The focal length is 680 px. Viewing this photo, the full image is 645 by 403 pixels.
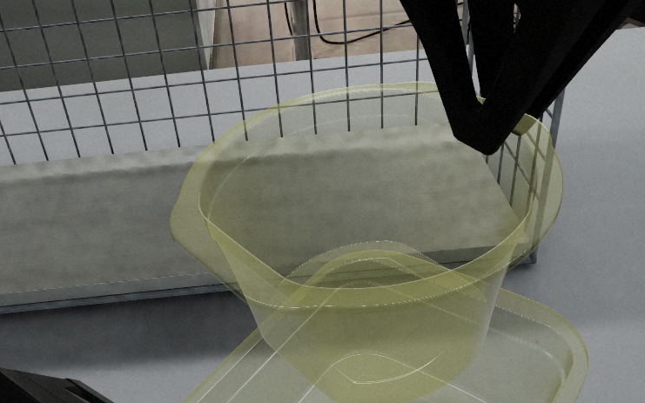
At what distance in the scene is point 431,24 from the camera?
19.2 centimetres

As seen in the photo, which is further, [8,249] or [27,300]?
[8,249]

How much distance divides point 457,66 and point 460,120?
1.8cm

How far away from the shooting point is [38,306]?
38.0 centimetres

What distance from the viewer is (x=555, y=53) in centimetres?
16.9

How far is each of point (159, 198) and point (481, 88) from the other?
0.271 meters

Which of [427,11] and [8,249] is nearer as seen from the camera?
[427,11]

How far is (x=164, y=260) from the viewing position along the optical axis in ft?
1.268

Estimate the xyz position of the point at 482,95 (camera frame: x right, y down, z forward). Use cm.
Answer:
(5.1, -3.4, 22.4)

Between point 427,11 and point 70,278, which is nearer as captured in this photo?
point 427,11

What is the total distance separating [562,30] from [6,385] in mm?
134

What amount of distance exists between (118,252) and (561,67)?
280mm

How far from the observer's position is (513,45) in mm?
172

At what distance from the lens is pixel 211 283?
380 mm

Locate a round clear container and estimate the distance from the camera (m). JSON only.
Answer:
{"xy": [314, 212], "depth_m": 0.249}

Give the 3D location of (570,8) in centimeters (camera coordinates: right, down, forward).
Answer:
(5.3, -4.1, 14.9)

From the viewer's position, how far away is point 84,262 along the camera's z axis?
39.0 cm

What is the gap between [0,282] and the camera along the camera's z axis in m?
0.380
